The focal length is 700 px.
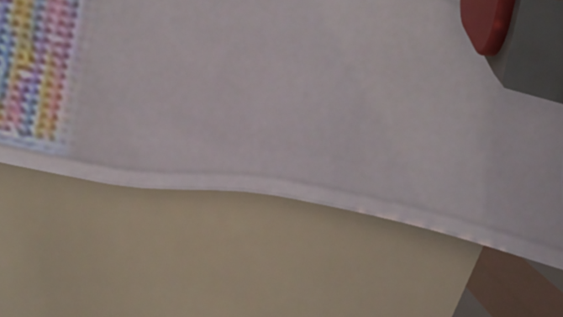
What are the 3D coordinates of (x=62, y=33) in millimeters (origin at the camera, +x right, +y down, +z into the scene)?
(-52, -30, 161)

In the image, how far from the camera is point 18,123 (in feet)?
0.542

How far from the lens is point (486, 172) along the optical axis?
17.8 cm

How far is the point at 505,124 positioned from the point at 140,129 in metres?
0.088

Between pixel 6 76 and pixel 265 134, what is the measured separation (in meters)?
0.064

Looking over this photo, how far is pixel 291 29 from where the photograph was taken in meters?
0.168

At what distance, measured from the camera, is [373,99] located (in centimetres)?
17.4

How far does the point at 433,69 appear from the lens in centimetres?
17.3

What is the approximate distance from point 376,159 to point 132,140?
0.060 m

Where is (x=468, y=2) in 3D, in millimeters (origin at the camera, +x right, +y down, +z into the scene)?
(35, -29, 135)

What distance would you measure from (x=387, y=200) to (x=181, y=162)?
0.169 feet

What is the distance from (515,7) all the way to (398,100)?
2.40 inches

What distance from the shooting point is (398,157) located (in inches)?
6.96

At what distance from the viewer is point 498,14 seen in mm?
116

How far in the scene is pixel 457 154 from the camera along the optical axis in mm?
177

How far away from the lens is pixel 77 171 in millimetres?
171

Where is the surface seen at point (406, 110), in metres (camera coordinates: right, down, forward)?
(0.030, -0.012, 0.174)
